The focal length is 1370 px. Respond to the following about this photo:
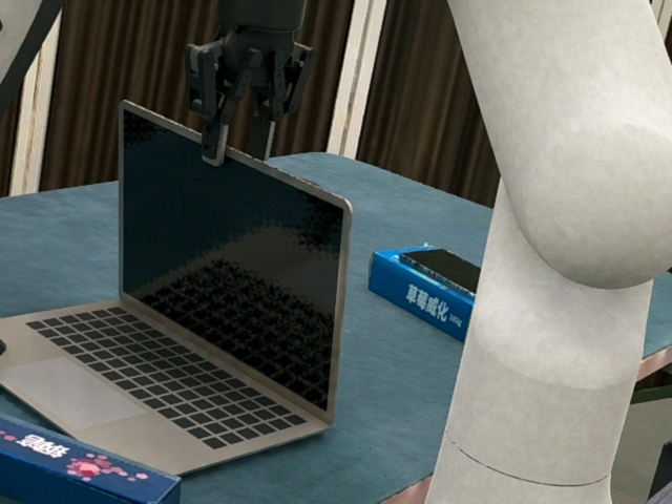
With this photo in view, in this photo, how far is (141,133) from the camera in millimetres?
1263

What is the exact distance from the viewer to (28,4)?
0.841m

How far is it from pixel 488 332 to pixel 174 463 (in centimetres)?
32.9

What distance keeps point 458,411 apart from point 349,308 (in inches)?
24.67

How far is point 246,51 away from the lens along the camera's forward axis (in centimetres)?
115.6

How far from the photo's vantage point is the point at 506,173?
77.7cm

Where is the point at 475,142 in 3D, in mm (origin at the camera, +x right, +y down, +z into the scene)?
(231, -182, 2280)

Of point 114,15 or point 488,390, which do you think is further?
point 114,15

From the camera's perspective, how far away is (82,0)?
213.4 cm

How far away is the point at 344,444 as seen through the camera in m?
1.173

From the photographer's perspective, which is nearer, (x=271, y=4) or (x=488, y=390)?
(x=488, y=390)

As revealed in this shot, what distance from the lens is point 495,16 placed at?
2.527ft

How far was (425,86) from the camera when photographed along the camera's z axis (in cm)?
223.8

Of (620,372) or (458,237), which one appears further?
(458,237)

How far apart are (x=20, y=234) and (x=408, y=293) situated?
17.09 inches

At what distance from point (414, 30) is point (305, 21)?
17.7 cm

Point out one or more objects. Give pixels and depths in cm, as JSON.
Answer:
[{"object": "blue box", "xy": [454, 311], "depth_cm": 146.5}, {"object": "silver laptop", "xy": [251, 331], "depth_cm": 122.0}, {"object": "black smartphone", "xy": [456, 271], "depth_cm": 151.6}]

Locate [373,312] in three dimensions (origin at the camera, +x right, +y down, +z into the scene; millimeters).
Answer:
(41, 66, 1497)
